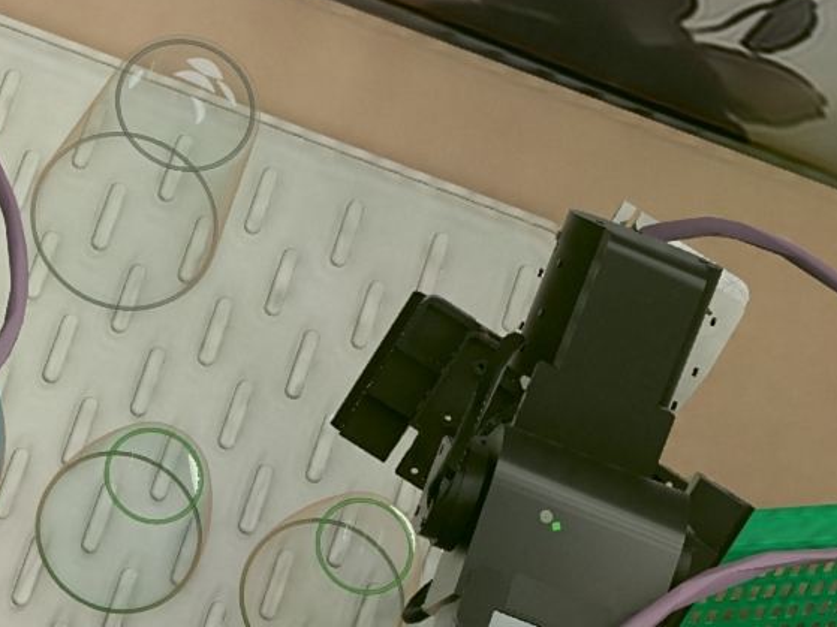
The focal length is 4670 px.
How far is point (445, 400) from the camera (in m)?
1.696
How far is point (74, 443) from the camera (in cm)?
202.7
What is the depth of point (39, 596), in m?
2.002
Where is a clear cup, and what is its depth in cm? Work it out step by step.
Pixel: (123, 163)
Edge pixels: (79, 120), (224, 225)
Size in the image = √((224 - 79)² + (225 - 120)²) = 179 px
True size ≈ 7.9 cm
Depth = focal length · true size / size in the image = 4670 · 7.9 / 179 = 206.1 cm
